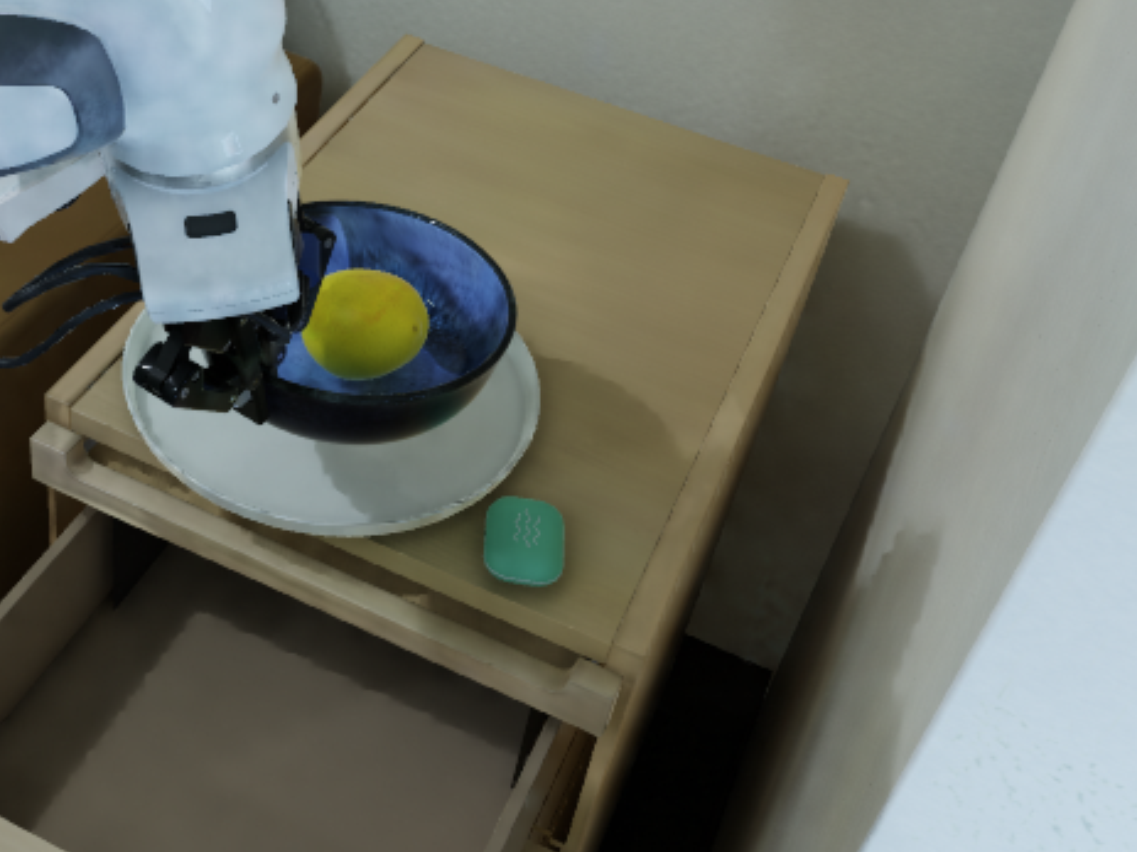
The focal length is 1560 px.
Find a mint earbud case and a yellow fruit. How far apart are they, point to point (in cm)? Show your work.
Mint earbud case: at (509, 531), depth ≈ 88.9 cm
Yellow fruit: at (391, 327), depth ≈ 85.6 cm
Gap across the image ≈ 13.5 cm
Depth gap = 88.9 − 85.6 = 3.3 cm
Distance = √(gap across the image² + depth gap²) = √(13.5² + 3.3²) = 13.9 cm
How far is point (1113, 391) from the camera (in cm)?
41.4
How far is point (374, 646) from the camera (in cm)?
106.2
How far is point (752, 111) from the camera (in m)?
1.302
